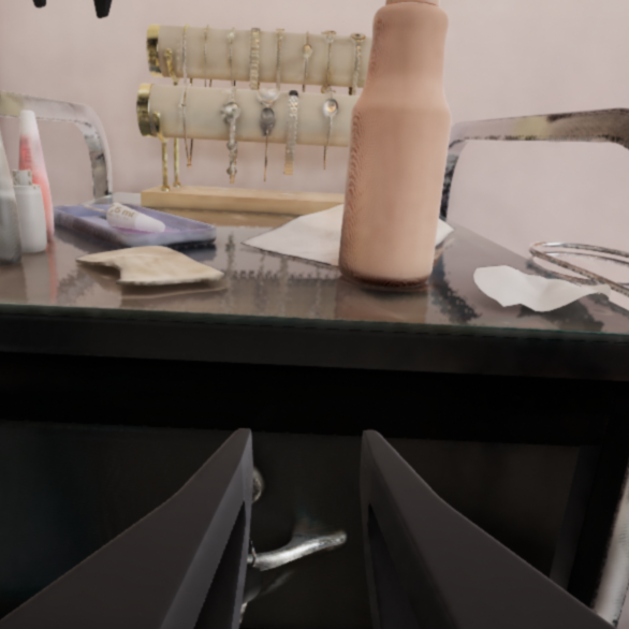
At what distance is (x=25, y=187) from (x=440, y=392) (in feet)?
0.899

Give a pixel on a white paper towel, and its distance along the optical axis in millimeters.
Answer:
(302,238), 405 millimeters

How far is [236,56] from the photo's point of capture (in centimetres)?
56.6

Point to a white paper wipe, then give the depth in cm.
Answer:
(527, 291), 28.8 cm

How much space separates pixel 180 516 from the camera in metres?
0.072

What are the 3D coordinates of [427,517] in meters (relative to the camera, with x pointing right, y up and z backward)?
(0.015, -0.027, -0.074)

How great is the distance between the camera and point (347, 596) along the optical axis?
32.1 centimetres

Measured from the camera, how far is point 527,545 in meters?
0.315

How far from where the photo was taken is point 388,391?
27.6 centimetres

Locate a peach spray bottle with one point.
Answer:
(392, 208)

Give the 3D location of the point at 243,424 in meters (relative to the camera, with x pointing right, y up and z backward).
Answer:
(-0.037, -0.057, -0.278)

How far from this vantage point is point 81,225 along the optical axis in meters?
0.394

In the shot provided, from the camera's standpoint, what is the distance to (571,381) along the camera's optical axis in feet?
0.918

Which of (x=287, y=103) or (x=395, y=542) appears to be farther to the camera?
(x=287, y=103)

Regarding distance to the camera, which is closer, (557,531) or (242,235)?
(557,531)

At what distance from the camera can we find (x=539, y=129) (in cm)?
40.9

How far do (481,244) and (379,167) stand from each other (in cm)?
21.4

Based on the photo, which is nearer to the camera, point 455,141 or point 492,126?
point 492,126

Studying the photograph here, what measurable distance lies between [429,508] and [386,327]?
0.178 m

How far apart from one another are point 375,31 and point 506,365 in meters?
0.186
